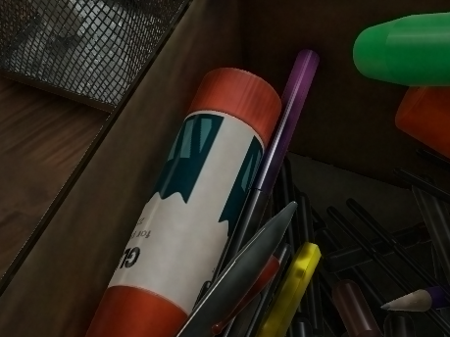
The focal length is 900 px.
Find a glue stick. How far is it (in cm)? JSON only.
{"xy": [241, 104], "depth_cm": 27.2}
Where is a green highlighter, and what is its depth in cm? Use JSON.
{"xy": [407, 62], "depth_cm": 21.7}
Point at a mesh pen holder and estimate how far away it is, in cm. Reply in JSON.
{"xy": [107, 59], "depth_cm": 40.2}
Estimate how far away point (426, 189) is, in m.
0.291
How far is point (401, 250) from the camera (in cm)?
30.0
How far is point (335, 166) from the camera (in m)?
0.357
